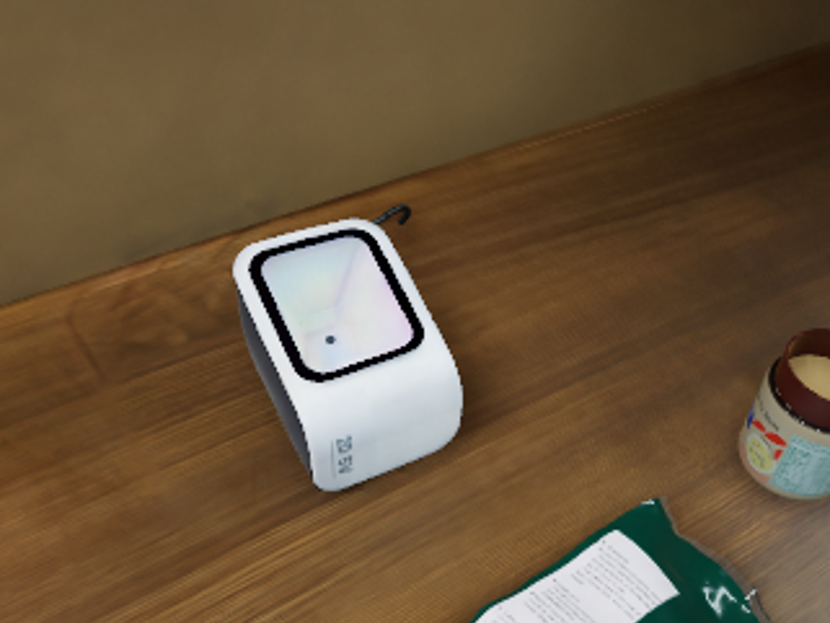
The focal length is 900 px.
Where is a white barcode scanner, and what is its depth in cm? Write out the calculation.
Location: (329, 342)
Edge pixels: (289, 234), (405, 464)
Apparent size = √((405 - 289)² + (464 - 234)²) = 258 px
Physical size ≈ 14.0 cm
Distance from the camera = focal length · physical size / apparent size = 900 · 14.0 / 258 = 48.8 cm
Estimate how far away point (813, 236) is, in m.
0.71
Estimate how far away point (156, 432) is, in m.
0.50
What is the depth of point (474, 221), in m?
0.67
